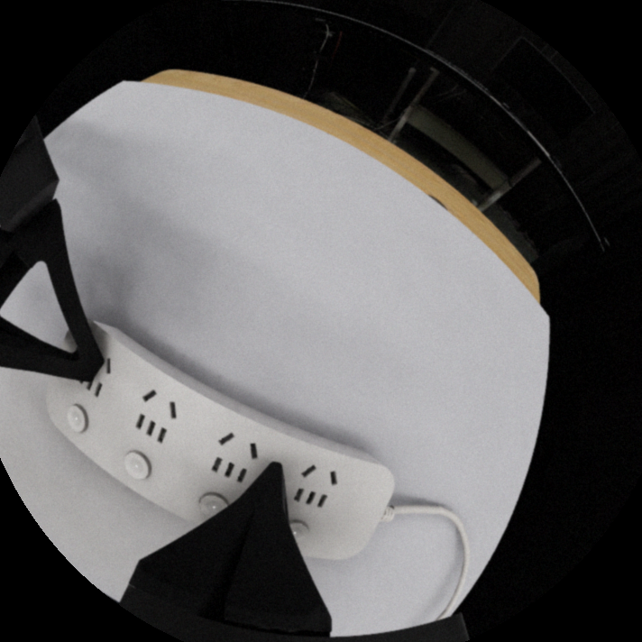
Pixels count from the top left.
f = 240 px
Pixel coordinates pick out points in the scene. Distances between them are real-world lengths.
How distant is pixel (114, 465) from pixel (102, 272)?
About 12.5 cm.
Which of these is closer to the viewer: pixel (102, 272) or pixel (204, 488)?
Pixel (204, 488).
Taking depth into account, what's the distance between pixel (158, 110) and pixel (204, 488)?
About 36.0 cm.
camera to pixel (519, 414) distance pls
About 19.2 cm.
